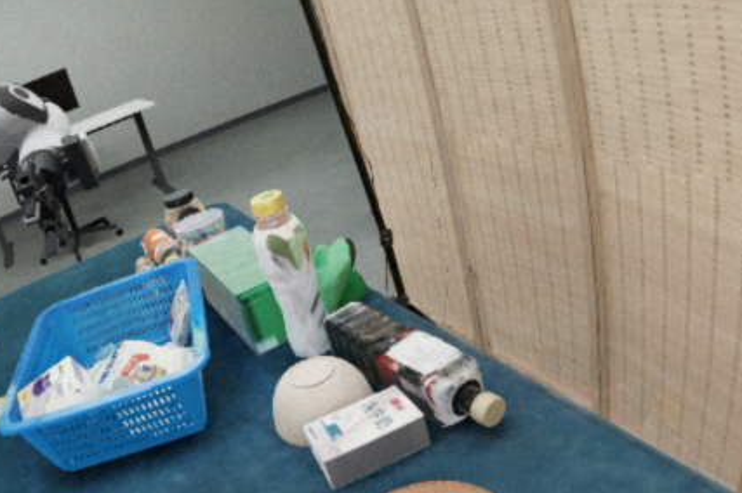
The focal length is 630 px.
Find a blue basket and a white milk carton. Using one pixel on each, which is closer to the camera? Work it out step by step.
Blue basket: at (58, 327), depth ≈ 92.1 cm
White milk carton: at (386, 441), depth ≈ 56.6 cm
Comparison: 56.6 < 92.1
Closer: white milk carton
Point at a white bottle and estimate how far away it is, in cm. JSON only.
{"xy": [287, 242], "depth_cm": 73.3}
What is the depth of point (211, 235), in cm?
119.6
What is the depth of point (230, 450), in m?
0.664
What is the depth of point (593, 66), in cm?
105.1
